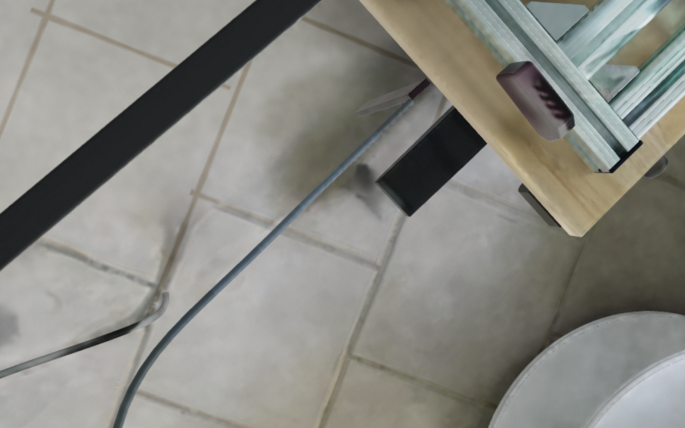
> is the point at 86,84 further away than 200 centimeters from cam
no
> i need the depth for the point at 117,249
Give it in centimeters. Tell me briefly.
That's 153 centimeters.
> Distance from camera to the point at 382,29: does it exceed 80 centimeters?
yes
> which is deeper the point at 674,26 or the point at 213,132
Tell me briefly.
The farther one is the point at 213,132.
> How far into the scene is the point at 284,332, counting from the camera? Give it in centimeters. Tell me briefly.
Its depth is about 157 centimeters.
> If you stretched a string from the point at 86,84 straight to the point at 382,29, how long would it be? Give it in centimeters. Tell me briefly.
45 centimeters
